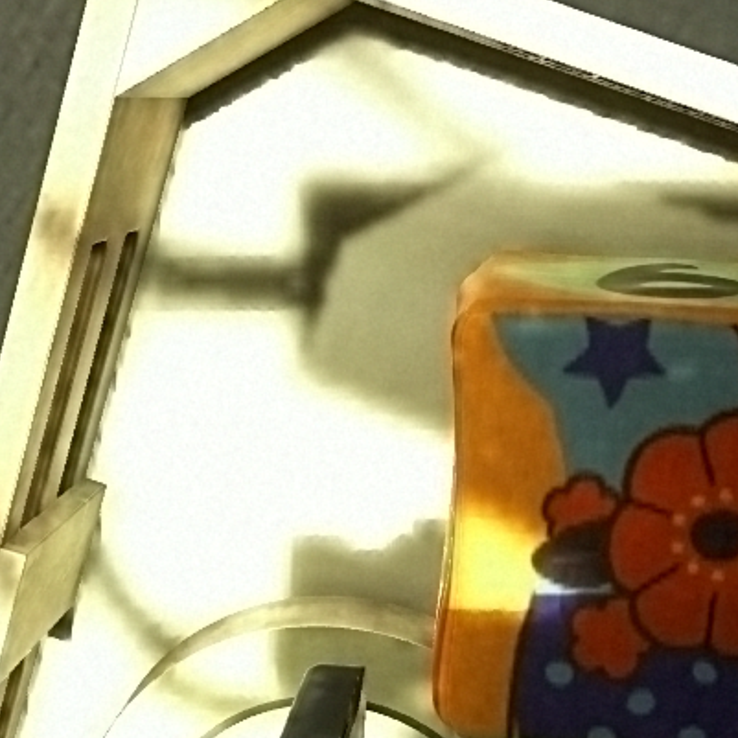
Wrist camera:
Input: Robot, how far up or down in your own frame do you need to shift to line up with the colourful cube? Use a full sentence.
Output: In the end effector frame, the vertical misalignment between the approach axis and the colourful cube is 20 millimeters up.
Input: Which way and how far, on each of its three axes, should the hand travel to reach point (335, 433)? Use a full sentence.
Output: The three-part move needed to put the fingertips on point (335, 433) is 64 millimeters to the left, 6 millimeters up and 119 millimeters forward.
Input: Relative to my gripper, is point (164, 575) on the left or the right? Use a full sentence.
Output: Point (164, 575) lies to the gripper's left.
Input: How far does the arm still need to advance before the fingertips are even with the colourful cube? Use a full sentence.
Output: Along the tool axis, the colourful cube sits beyond the tool tip by 41 millimeters.
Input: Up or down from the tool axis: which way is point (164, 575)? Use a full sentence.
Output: For pointing at point (164, 575), the required vertical shift in the tool frame is down.
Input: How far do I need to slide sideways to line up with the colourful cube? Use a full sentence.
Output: I need to move sideways to line up with the colourful cube, and the move is 7 millimeters to the right.
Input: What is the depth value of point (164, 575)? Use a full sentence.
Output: Measured from the camera, point (164, 575) is 295 millimeters away.
